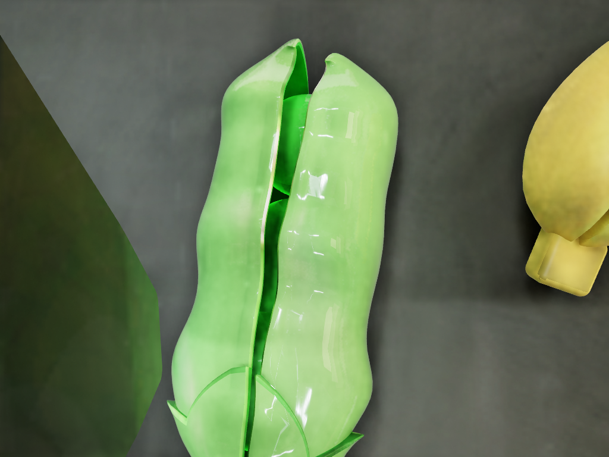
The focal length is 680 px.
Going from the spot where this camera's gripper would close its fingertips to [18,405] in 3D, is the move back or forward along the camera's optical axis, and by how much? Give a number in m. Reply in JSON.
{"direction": "back", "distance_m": 0.040}

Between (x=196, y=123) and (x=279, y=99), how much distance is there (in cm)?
3.6

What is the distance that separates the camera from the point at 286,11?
15.2 centimetres

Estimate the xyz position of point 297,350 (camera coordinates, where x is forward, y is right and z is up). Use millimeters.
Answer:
(110, -1, -20)

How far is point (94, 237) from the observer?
0.06m

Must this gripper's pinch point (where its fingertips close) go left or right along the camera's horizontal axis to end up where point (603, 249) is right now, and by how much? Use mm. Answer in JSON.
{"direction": "right", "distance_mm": 42}

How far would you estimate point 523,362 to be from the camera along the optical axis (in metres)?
0.13

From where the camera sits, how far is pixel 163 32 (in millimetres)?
154

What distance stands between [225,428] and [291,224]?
0.03m

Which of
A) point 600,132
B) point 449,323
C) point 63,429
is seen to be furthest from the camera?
point 449,323

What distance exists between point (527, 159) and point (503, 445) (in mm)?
53

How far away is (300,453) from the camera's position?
108mm

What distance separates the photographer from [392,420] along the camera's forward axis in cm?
12.9

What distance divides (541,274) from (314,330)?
4.3 centimetres

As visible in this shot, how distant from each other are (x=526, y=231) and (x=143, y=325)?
86mm

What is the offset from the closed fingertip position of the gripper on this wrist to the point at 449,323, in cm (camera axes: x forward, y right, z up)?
(4.5, 1.7, -0.5)

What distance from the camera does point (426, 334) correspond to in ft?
0.43

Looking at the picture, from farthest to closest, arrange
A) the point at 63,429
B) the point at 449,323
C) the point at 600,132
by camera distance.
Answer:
the point at 449,323 → the point at 600,132 → the point at 63,429

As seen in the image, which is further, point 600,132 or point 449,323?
point 449,323

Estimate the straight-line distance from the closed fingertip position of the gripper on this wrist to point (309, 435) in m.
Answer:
0.03

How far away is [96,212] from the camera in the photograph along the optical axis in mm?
62

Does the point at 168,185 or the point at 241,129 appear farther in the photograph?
the point at 168,185

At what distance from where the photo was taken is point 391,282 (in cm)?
13.5

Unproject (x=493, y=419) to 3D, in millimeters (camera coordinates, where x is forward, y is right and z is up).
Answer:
(127, 36, -36)

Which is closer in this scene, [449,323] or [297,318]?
[297,318]

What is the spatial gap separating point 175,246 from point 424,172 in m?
0.05

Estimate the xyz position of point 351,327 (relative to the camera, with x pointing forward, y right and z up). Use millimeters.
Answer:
(114, 8, -17)
